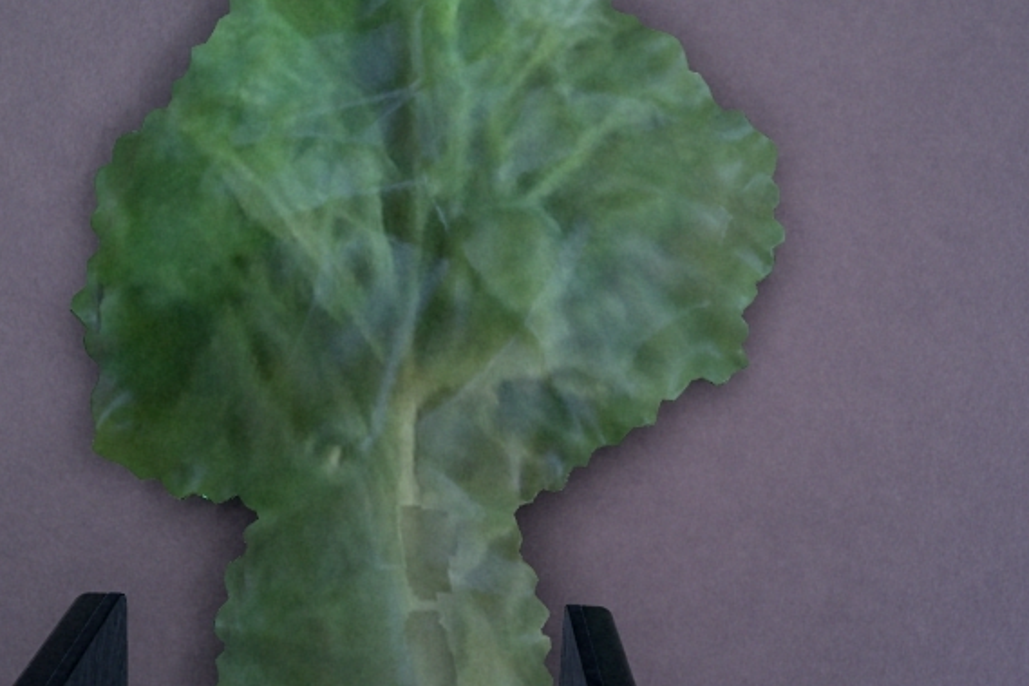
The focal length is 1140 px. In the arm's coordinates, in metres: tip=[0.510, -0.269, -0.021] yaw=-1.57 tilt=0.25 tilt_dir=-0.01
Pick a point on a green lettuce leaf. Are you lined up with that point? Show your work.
Green lettuce leaf: pixel (378, 181)
Where the gripper would land: (356, 615)
Offset right in the image ≈ 0.000 m
Offset up in the image ≈ 0.072 m
Image right, in the arm's axes = (cos(yaw), sin(yaw)) = (cos(-1.57), sin(-1.57)) = (0.001, -1.000)
Image up, in the arm's axes = (-sin(yaw), cos(yaw)) = (1.000, 0.001)
Move = offset right × image right + offset up × image up = 0.000 × (0.001, -1.000) + 0.072 × (1.000, 0.001) = (0.072, 0.000) m
New position = tip + move = (0.510, -0.269) + (0.072, 0.000) = (0.582, -0.269) m
Length of the move = √(0.072² + 0.000²) = 0.072 m
Lined up (within 0.02 m)? 0.072 ≥ 0.02, so no
